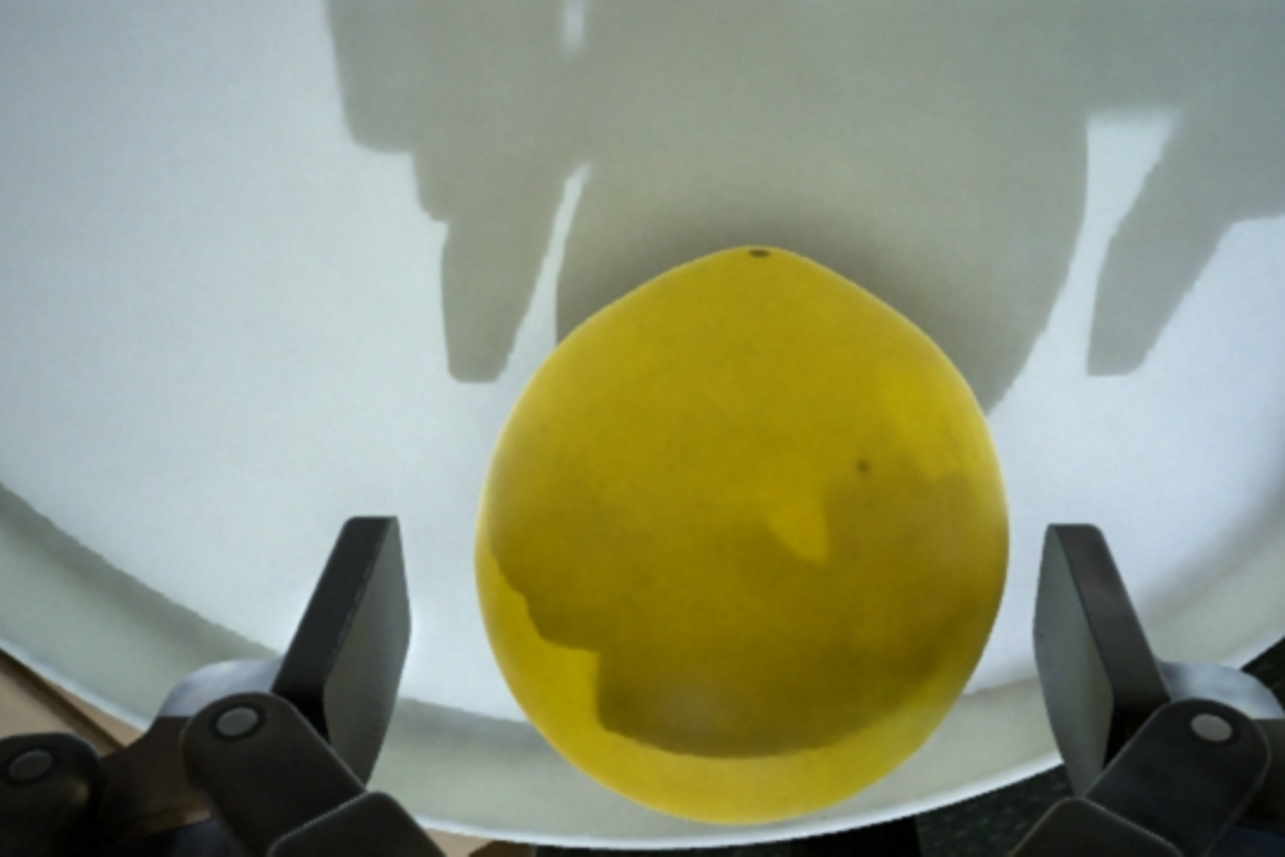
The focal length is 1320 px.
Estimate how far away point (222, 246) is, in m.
0.187
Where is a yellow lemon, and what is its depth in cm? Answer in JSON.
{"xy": [669, 532], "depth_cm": 14.3}
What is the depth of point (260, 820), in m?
0.124
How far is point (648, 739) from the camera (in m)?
0.152
